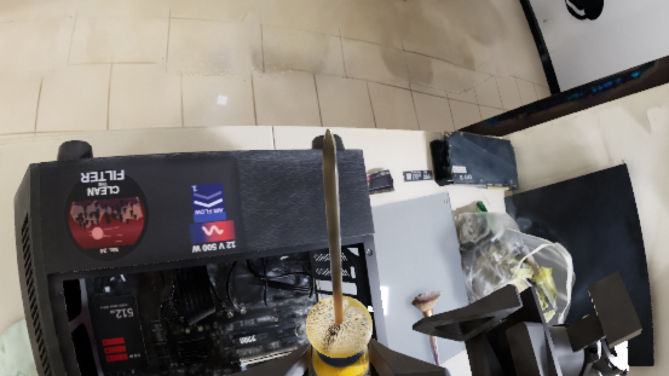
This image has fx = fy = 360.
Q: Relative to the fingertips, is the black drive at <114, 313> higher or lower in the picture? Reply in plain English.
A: The black drive at <114, 313> is higher in the picture.
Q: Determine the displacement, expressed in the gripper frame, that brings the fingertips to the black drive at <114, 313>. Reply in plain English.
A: The gripper should go 290 mm to the left, 94 mm down and 192 mm forward.
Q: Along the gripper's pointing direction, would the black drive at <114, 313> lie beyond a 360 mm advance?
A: No
